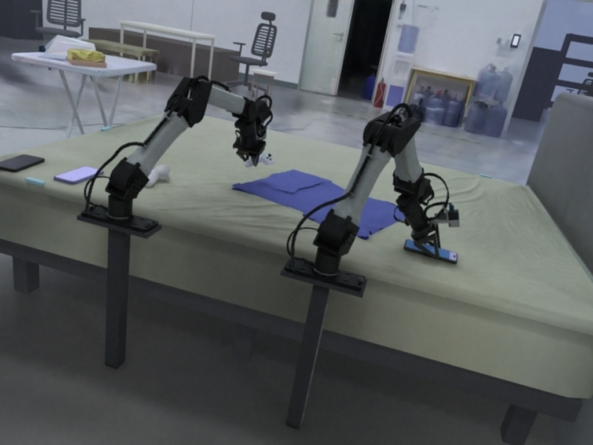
Which is closer: pixel (244, 105), the blue cloth at (288, 182)? Tell me briefly. Closer: pixel (244, 105)
Checking: how far is the black phone at (18, 167) from my camera right now? No need to be exact. Tell me briefly. Approximately 5 feet.
Pixel (119, 182) or pixel (301, 197), which one's closer? Tell me briefly. Pixel (119, 182) is closest.
Can you measure pixel (390, 214) to the black phone at (18, 167)? No need to be exact. Tell me briefly. Straight line: 4 feet.
